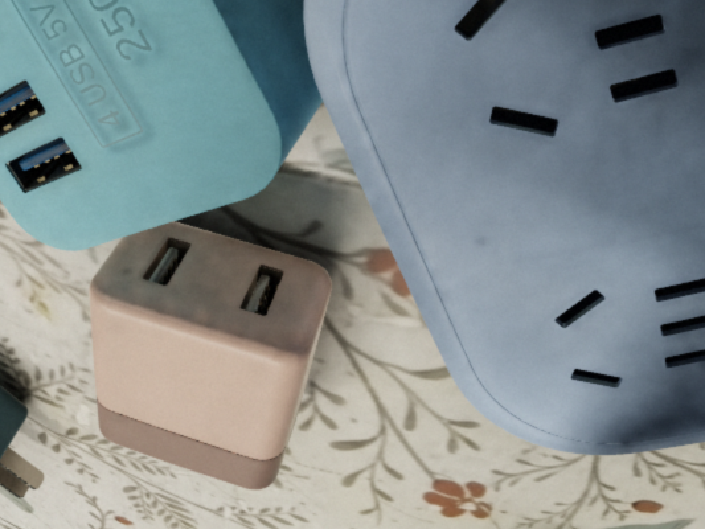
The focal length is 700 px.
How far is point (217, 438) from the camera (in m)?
0.132
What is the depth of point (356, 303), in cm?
13.9
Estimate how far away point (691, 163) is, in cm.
7.0
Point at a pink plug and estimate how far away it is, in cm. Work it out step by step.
Location: (201, 393)
Edges: (91, 320), (306, 382)
Size in the image = √((306 − 91)² + (382 − 320)²) = 224 px
True size ≈ 3.9 cm
Distance = focal length × true size / size in the image = 700 × 3.9 / 224 = 12.2 cm
